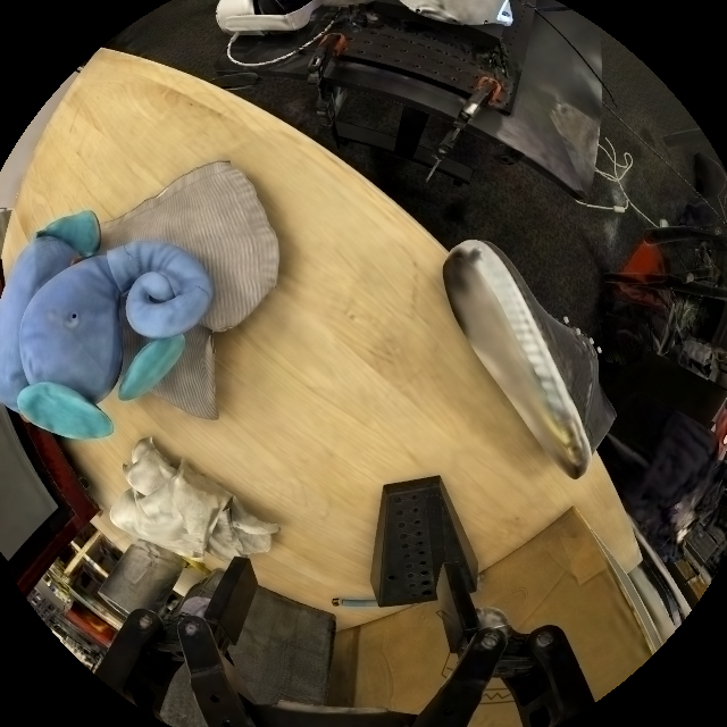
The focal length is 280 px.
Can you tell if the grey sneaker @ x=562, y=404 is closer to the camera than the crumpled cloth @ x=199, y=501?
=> Yes
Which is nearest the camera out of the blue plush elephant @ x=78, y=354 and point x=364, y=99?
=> blue plush elephant @ x=78, y=354
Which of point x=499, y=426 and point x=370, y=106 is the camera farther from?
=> point x=370, y=106
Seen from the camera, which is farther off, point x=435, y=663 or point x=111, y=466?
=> point x=111, y=466
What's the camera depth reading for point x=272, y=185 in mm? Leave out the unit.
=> 185
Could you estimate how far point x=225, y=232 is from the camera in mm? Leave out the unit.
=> 175
